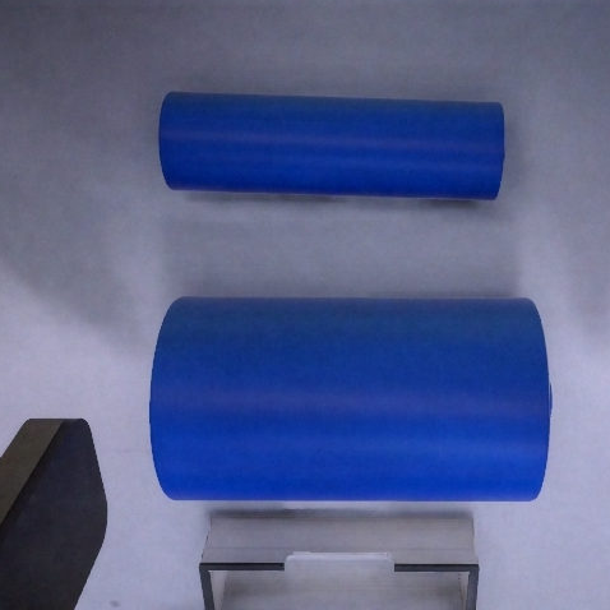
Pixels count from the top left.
Sighting down the gripper, is the thin blue rod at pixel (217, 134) within 3 centimetres of that line? no
How should I move — left/right, up/down — so the gripper aims at pixel (87, 61)? 4.2 centimetres left, then 5.0 centimetres up
What distance lies between pixel (378, 527) and the tips of the gripper? about 5.1 centimetres
What 3D move, in the hand's own frame, puts the fingertips on pixel (46, 319)? 5.8 centimetres left, then 0.5 centimetres up, then 3.2 centimetres forward
Tool tip moves 4 centimetres along its heading. Still short of the thin blue rod afterwards? no
What advance is still needed to bring the fingertips level with pixel (87, 61)? about 3.2 centimetres
